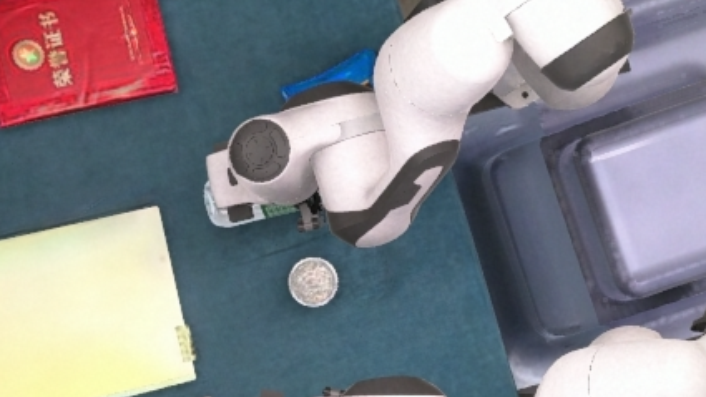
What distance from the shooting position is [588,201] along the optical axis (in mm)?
4102

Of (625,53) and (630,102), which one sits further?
(630,102)

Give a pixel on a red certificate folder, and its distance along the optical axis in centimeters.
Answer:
(73, 40), 406.4 centimeters

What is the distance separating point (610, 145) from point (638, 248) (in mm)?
128

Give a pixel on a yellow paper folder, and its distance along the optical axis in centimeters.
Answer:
[5,296], 404.6 centimeters

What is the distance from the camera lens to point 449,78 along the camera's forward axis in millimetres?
3425

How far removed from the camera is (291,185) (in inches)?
146.55

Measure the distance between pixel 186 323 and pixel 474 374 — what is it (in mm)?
350

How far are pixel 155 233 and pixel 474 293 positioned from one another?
39.0 centimetres

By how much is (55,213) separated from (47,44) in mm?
202

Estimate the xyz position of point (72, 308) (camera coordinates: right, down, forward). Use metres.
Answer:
(-0.334, 0.130, 4.051)

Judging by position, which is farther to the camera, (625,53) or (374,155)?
(374,155)

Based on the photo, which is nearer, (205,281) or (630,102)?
(205,281)

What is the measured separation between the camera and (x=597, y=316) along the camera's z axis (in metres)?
4.260

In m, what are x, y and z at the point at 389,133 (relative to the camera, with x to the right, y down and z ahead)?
(0.038, -0.068, 3.559)

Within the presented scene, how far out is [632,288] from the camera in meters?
4.086

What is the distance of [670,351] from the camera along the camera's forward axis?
3.378m

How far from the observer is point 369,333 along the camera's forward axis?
4080 mm

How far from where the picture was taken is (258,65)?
13.414 feet
